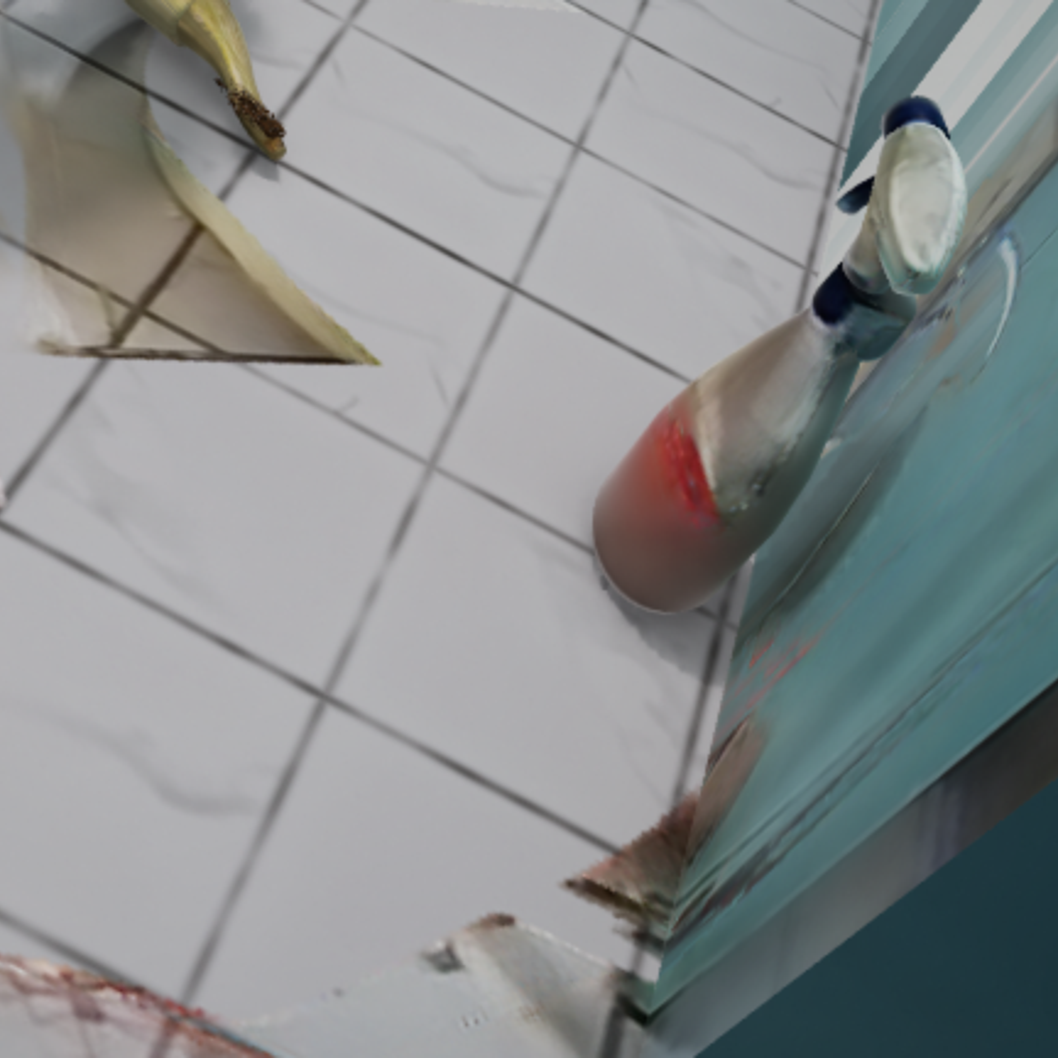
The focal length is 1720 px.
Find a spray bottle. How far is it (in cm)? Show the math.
Position in the image: (701, 459)
Opposite edges: (666, 406), (785, 515)
Apparent size = sqrt((785 - 666)**2 + (515 - 406)**2) = 161 px
Physical size ~ 7.0 cm
Depth = focal length * physical size / apparent size = 1720 * 7.0 / 161 = 74.8 cm
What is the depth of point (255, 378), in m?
0.780
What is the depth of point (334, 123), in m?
0.923
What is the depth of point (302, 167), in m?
0.889
